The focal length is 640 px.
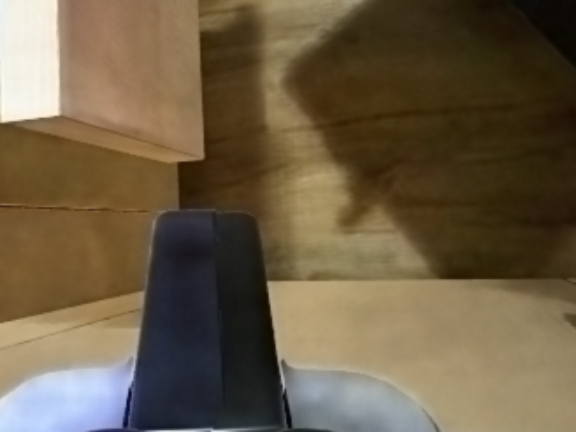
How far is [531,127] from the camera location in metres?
0.903

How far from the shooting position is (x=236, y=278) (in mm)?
61

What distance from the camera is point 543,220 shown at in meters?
0.899

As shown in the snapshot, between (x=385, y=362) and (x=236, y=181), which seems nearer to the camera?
(x=385, y=362)

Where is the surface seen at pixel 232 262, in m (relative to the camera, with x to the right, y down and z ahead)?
(-0.006, 0.005, 0.064)

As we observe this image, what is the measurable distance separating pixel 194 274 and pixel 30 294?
54.5cm

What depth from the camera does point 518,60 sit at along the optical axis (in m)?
0.906

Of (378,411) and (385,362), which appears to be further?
(385,362)

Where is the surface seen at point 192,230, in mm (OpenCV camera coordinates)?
(-11, 2, 69)

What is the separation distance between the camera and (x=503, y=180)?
2.985 feet

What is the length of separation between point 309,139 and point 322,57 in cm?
12.6

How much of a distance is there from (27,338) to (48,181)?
7.83 inches

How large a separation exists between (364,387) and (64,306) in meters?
0.602

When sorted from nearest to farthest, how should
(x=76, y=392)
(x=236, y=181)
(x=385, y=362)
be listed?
1. (x=76, y=392)
2. (x=385, y=362)
3. (x=236, y=181)

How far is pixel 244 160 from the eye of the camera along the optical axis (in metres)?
0.989

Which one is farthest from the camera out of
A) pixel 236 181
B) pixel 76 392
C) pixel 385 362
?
pixel 236 181

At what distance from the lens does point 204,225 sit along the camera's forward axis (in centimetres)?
7.1

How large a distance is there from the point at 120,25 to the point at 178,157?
0.071 meters

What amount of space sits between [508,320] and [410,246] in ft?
1.517

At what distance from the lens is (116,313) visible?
22.07 inches

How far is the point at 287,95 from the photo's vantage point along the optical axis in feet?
3.201

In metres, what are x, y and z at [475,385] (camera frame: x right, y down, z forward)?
(0.078, 0.072, 0.288)
